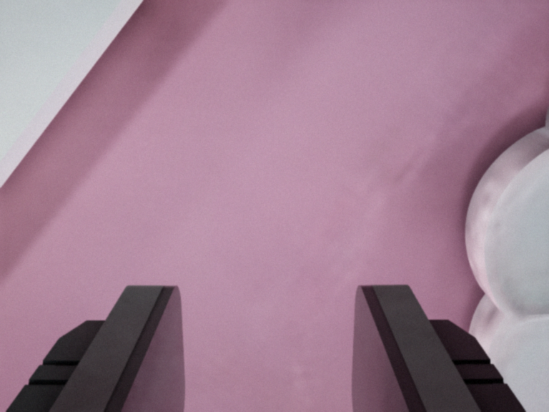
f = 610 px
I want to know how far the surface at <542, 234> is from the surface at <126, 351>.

roughly 13.2 cm

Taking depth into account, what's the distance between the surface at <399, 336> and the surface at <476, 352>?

Estimated: 1.1 cm.

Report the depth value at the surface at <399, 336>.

Estimated at 7.0 cm.

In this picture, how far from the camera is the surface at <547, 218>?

It's 16.3 cm away.

